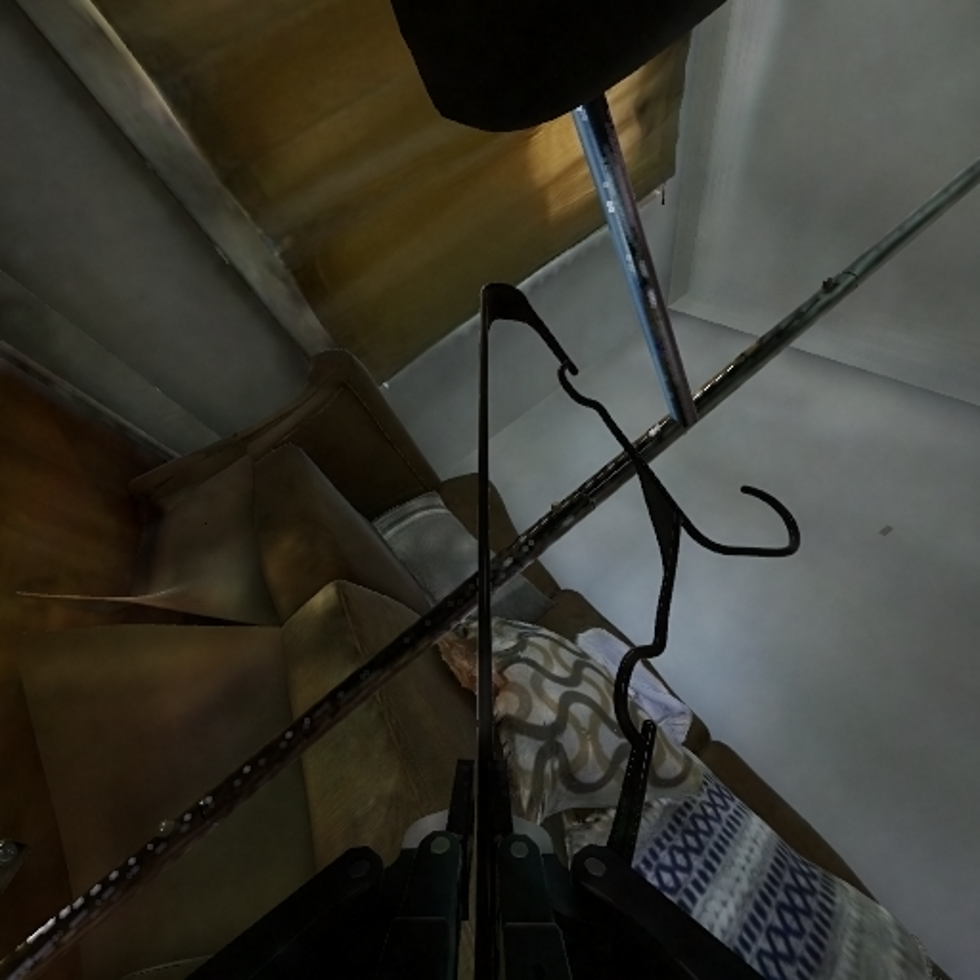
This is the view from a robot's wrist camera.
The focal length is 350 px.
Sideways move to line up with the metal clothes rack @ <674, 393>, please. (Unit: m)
right 0.155
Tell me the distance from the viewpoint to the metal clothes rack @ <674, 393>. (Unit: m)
0.291
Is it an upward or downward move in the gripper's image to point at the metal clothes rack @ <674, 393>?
up
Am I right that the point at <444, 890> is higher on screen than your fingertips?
no
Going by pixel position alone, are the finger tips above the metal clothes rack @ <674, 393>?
no
